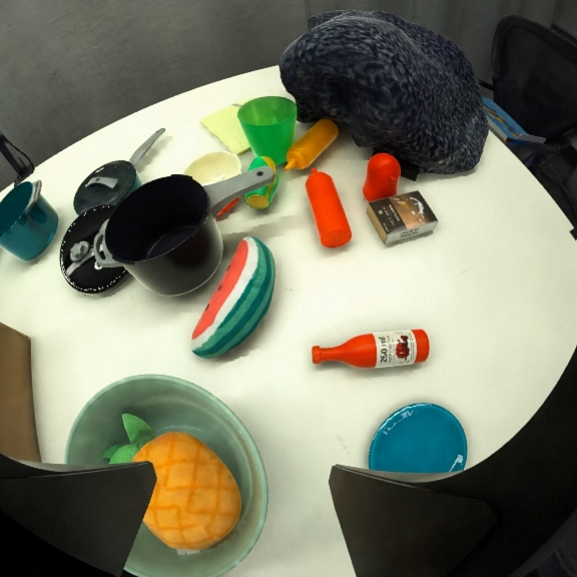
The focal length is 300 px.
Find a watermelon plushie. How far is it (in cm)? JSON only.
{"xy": [220, 318], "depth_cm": 26.8}
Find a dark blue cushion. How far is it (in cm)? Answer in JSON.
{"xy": [359, 53], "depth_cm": 24.2}
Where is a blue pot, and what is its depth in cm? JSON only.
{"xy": [24, 234], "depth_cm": 36.0}
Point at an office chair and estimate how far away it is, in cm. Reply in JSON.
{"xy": [536, 103], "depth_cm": 63.4}
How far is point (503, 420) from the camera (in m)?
0.219
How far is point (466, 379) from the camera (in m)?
0.247
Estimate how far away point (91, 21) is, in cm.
46.6
